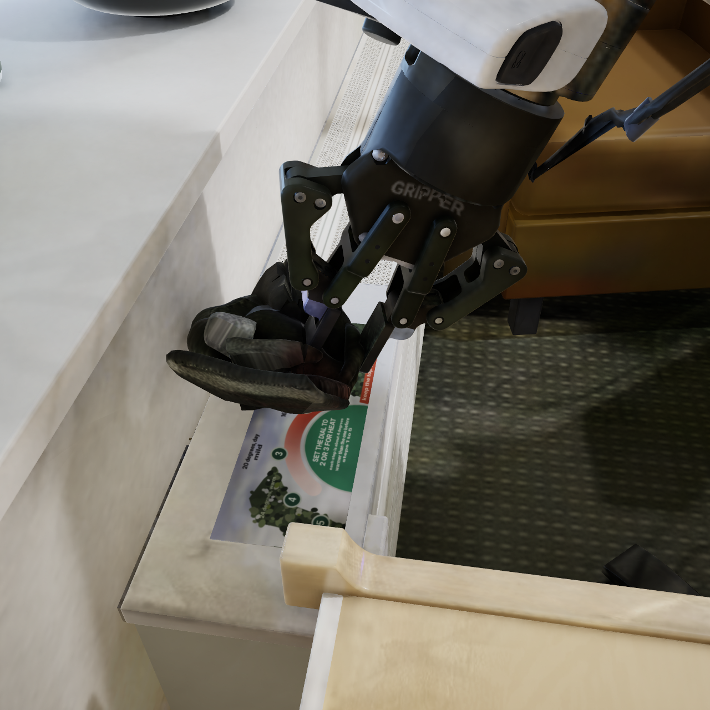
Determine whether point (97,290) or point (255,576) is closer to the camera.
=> point (97,290)
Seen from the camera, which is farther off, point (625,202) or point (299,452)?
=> point (625,202)
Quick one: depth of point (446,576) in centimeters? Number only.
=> 30.4
